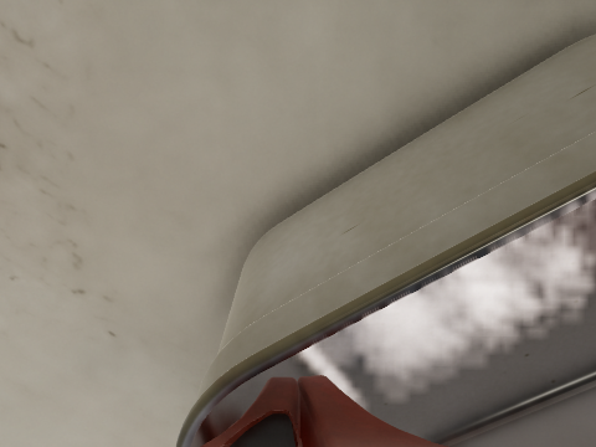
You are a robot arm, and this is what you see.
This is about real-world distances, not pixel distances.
> How much distance lies between pixel x=82, y=174 and pixel x=385, y=183, point to point?
The segment joining pixel x=82, y=174 and pixel x=385, y=183 has a length of 7.8 centimetres.
> Tell me how far it is between pixel x=205, y=70 and pixel x=32, y=159.
Going straight from pixel x=205, y=70 to pixel x=32, y=159 covers 5.2 centimetres.
> Checking: how far is pixel x=385, y=183 from my camera right now?
Pixel x=385, y=183 appears at a camera distance of 11.0 centimetres.
